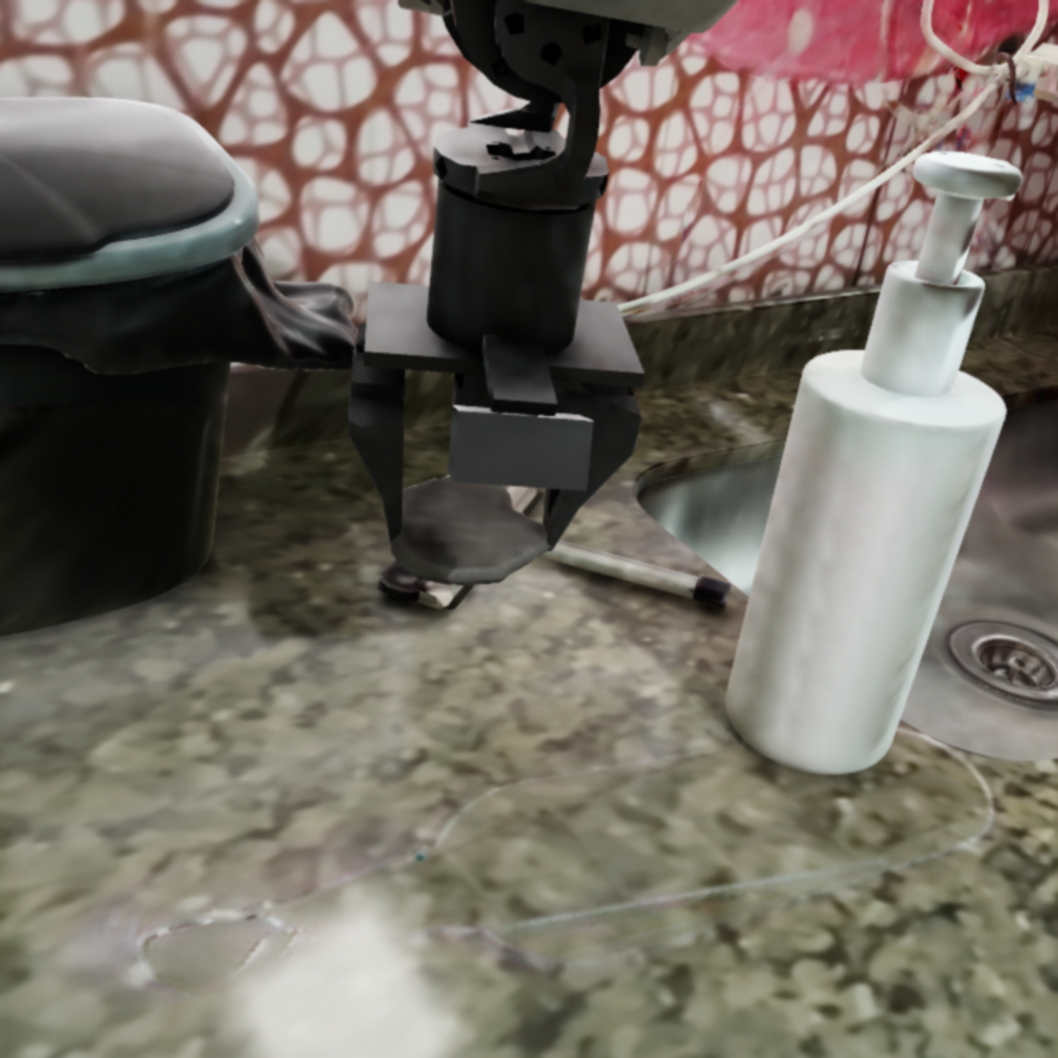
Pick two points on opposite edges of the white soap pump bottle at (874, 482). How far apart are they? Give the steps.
True size ≈ 24.3 cm
Edges: (781, 763), (983, 157)
Size in the image = √((983 − 781)² + (763 − 157)²) = 639 px
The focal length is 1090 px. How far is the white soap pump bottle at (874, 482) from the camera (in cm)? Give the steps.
Distance = focal length × true size / size in the image = 1090 × 24.3 / 639 = 41.5 cm
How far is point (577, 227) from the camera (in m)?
0.380
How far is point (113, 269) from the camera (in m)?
0.407
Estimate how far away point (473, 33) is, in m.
0.335
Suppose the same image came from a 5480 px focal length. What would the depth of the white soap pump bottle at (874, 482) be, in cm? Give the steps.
Distance = focal length × true size / size in the image = 5480 × 24.3 / 639 = 208.4 cm
